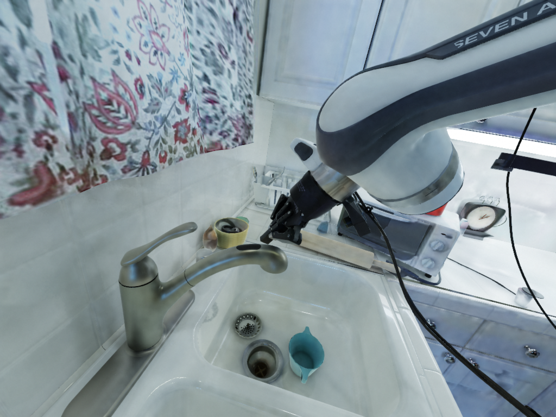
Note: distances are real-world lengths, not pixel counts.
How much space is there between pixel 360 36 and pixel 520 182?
1.078m

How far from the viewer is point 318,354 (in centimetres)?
57.7

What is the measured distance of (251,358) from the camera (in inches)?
24.03

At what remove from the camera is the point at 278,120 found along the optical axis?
115.4 centimetres

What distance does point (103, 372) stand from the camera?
326 mm

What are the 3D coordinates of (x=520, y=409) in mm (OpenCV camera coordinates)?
(304, 251, 263)

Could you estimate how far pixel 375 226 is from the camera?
2.530 feet

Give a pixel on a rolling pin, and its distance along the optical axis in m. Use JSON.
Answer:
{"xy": [362, 261], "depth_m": 0.686}

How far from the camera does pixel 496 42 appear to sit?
0.120 m

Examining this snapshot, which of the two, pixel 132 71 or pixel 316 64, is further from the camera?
pixel 316 64

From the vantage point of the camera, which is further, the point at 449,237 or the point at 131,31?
the point at 449,237

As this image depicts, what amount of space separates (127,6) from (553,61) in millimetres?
352

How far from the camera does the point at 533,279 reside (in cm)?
82.0

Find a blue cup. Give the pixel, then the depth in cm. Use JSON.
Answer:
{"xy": [313, 351], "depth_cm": 59.7}

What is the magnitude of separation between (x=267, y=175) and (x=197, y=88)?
0.762m

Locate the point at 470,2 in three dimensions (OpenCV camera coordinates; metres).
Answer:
(0.583, -0.622, 0.635)

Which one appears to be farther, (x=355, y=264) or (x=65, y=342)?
(x=355, y=264)

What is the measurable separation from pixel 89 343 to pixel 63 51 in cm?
39.9

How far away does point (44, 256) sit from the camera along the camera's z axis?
9.71 inches

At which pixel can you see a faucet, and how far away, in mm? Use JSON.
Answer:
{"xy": [152, 309], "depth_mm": 332}
